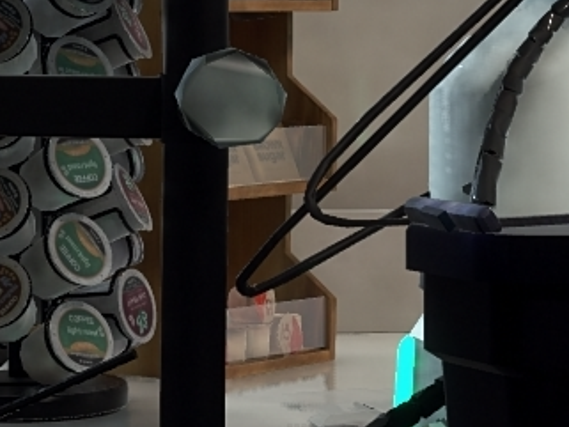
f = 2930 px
Input: What distance is the spot at (116,236) from the camera at?
Output: 1.96 metres
Input: If I'm looking through this camera, how far away is the spot at (84,9)?
Output: 1.89 metres
Input: What's the extra depth of the spot at (7,208) beyond the spot at (174,286)?
Output: 0.72 metres
Input: Looking at this photo, what's the depth of the spot at (257,217)?
Output: 2.27 metres
Input: Please tell me the depth of the spot at (107,225) as seen from the camera.
Output: 1.95 metres
Input: What's the depth to the spot at (46,287)?
Output: 1.92 metres
Input: Kindly provide the distance between the spot at (84,9) and the spot at (107,225).
Output: 0.15 metres
